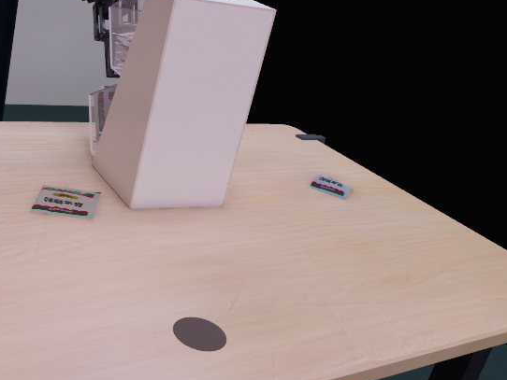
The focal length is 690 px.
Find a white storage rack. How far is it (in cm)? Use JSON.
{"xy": [189, 34], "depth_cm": 75.0}
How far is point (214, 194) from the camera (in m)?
0.866
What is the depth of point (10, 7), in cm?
152.5
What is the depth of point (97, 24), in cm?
98.8
